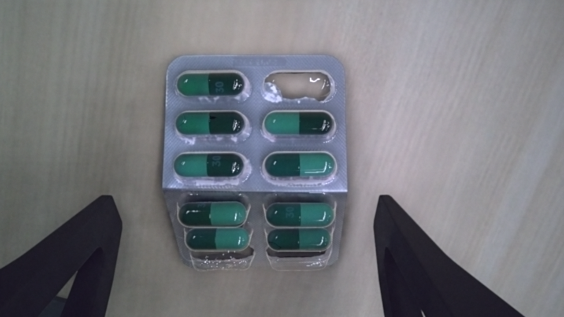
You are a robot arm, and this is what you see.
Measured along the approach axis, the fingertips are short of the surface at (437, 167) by 2 centimetres.
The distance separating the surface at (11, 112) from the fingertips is 9 centimetres.
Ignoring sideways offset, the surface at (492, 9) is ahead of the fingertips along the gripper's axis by 5 centimetres.
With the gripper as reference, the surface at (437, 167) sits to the right.
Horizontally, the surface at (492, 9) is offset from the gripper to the right.
